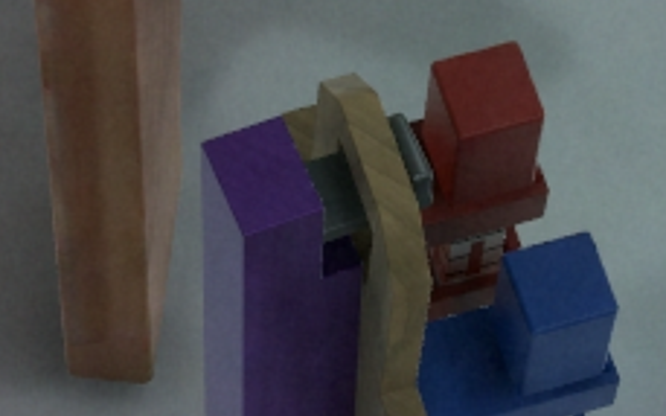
- What's the range from the camera to the wooden dispenser stand @ [106, 213]? [mm]
- I'd estimate 683 mm.
- camera distance: the spot at pixel [13, 187] less than the spot at pixel [376, 164]? Reply YES or NO.
- NO
- The spot at pixel [15, 321] is how far from the camera? [mm]
- Approximately 743 mm.
- What's the camera's distance to the spot at pixel [647, 94]? [mm]
- Roughly 766 mm from the viewpoint.
